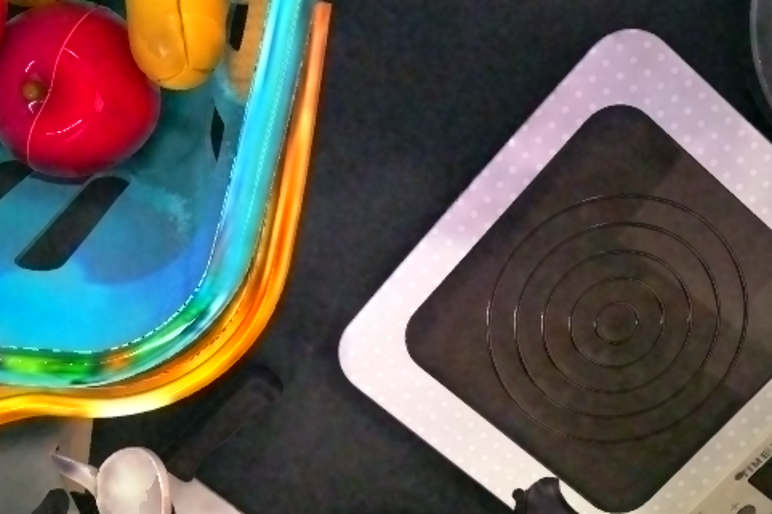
Does the ray from the fingers go within 0.04 metres of point 543,159?
[1] Yes
[2] No
[2]
Looking down from my wrist, is the red fruit at 29,36 off to my left?
[1] Yes
[2] No
[1]
I need to know whether the toy spoon at 132,495 is less than 0.3 metres from the hand's fingertips.
[1] Yes
[2] No
[1]
you're the gripper. is point 183,149 less than 0.3 metres from your fingertips?
[1] No
[2] Yes
[2]
Advance the TCP 0.08 metres along its approach direction: would it remain short of the red fruit at 29,36?
[1] Yes
[2] No
[1]
